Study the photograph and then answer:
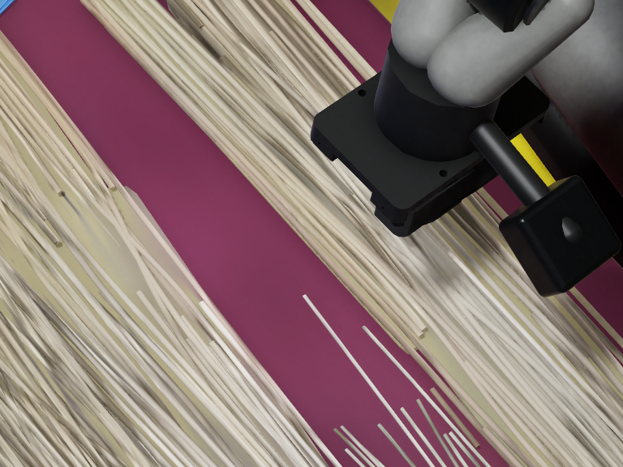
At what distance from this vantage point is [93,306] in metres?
1.125

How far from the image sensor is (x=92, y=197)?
115.7 centimetres

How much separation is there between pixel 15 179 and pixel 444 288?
0.796 ft

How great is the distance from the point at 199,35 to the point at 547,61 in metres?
0.228

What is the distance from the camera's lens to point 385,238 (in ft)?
3.700

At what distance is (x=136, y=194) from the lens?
1.166 m

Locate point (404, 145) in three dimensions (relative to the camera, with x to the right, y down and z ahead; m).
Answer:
(0.043, -0.041, 1.002)

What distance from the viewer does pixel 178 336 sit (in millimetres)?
1123

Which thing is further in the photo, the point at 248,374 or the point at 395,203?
the point at 248,374

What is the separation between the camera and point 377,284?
1.130 meters

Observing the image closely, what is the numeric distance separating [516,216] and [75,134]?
30.0 cm

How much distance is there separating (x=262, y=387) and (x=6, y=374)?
132mm

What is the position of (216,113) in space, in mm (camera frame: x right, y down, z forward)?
(-51, -65, 1166)

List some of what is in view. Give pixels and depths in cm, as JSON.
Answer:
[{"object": "thin stick", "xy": [358, 296], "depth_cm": 112.6}]

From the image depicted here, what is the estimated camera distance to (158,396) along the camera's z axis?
1105 millimetres

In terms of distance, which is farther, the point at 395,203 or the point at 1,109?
the point at 1,109

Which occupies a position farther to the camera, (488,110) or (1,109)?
(1,109)

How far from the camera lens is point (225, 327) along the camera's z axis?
112.8cm
